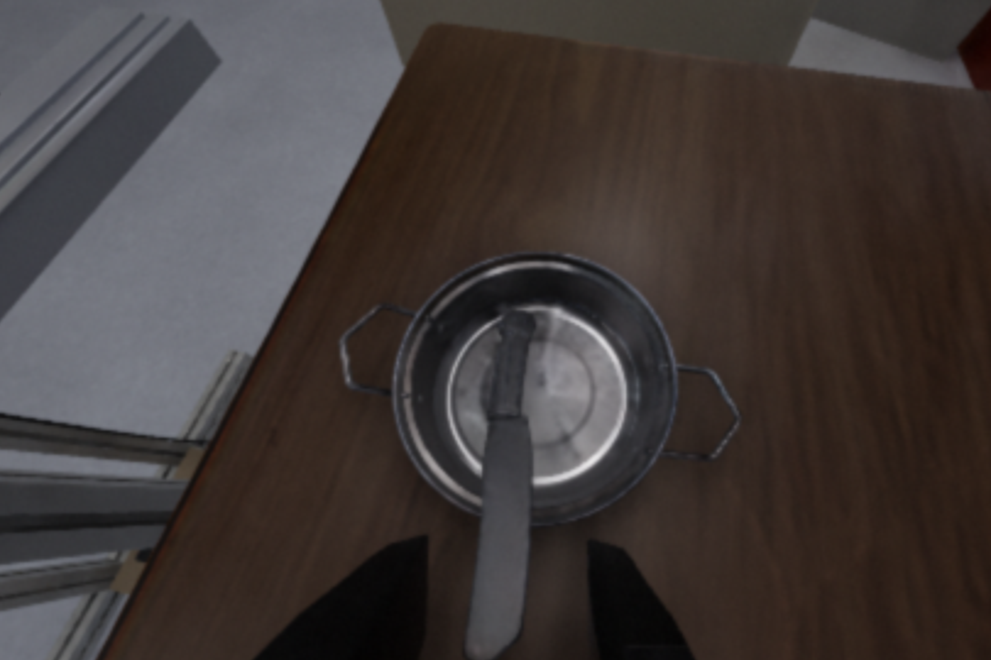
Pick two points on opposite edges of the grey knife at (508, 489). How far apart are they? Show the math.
Actual span: about 1.6 cm
Edges: (482, 486), (533, 492)
Span in the image = sqrt((533 - 482)^2 + (492 - 486)^2) = 51 px
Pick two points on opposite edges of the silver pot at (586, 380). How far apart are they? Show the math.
Actual span: about 10.1 cm
Edges: (482, 261), (595, 513)
Span in the image = sqrt((595 - 482)^2 + (513 - 261)^2) = 276 px
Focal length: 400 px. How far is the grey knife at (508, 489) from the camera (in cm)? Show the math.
Depth = focal length * actual span / span in the image = 400 * 1.6 / 51 = 12.5 cm
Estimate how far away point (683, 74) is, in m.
0.25
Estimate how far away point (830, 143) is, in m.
0.23
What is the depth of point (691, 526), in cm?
14.7
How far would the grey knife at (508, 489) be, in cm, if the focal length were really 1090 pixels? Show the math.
Depth = focal length * actual span / span in the image = 1090 * 1.6 / 51 = 34.2 cm
